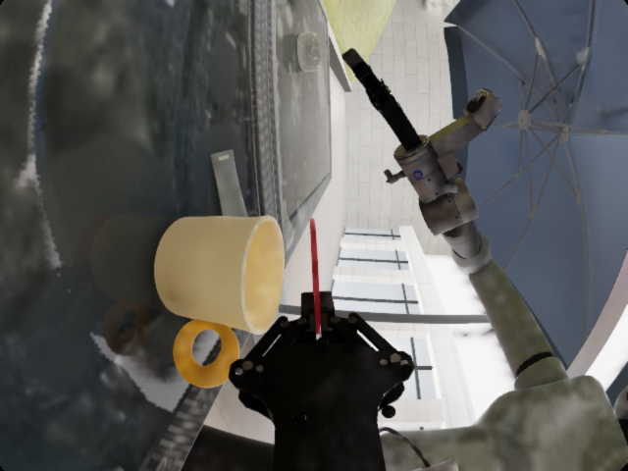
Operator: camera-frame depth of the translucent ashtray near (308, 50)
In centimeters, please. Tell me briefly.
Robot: Close to 51.1 cm.
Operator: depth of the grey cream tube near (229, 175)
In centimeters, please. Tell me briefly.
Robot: Close to 27.9 cm.
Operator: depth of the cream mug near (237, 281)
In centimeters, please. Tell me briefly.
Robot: Close to 16.0 cm.
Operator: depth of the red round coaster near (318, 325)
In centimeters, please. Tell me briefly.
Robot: Close to 17.0 cm.
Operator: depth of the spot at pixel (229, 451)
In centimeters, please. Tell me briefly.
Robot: Close to 23.2 cm.
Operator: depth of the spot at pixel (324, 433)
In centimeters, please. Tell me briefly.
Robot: Close to 8.7 cm.
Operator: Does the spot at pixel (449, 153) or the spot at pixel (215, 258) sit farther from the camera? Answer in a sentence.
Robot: The spot at pixel (449, 153) lies farther out.
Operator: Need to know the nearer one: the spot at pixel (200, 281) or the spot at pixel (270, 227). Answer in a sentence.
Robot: The nearer one is the spot at pixel (200, 281).
